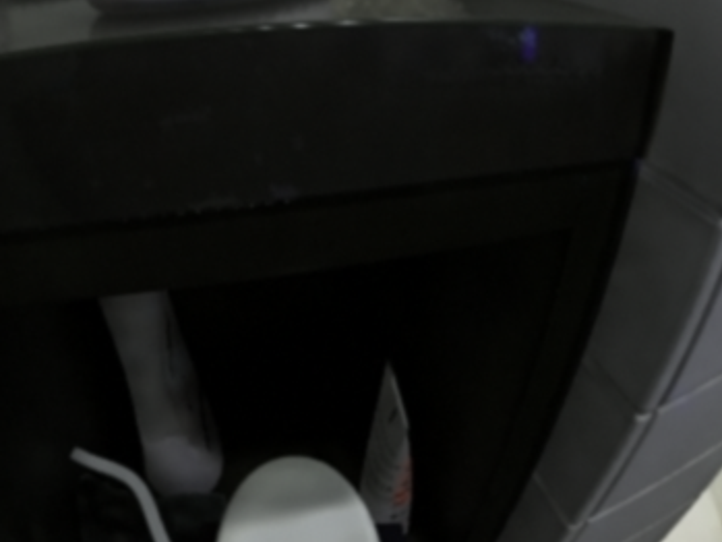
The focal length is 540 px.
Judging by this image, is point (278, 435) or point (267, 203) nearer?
point (267, 203)

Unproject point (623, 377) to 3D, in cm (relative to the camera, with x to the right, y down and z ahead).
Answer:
(8.8, 3.8, 16.7)

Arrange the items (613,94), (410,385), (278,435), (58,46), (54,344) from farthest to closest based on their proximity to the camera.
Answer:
(278,435)
(410,385)
(54,344)
(613,94)
(58,46)

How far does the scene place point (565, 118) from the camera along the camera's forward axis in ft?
0.398

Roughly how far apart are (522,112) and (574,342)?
0.094 meters

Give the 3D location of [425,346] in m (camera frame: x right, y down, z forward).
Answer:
(0.033, 0.039, 0.276)

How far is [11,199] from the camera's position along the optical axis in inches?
3.60

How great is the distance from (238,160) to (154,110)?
0.064 feet

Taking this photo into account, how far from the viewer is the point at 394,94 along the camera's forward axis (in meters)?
0.104

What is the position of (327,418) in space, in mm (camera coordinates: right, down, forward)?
(-22, 105, 374)

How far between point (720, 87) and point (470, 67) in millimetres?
68

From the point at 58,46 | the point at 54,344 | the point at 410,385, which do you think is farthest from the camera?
the point at 410,385

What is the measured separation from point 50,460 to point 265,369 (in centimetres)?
20.5

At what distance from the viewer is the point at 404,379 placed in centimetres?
31.6

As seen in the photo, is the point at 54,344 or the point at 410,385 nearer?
the point at 54,344

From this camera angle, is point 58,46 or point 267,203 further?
point 267,203

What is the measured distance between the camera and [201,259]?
4.55 inches

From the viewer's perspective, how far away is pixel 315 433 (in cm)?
36.3

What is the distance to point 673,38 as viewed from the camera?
11.8cm

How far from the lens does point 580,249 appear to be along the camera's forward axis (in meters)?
0.152

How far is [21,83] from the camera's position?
0.262 ft

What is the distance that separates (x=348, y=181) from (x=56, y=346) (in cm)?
22.9

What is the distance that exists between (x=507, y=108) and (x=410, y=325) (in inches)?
7.45
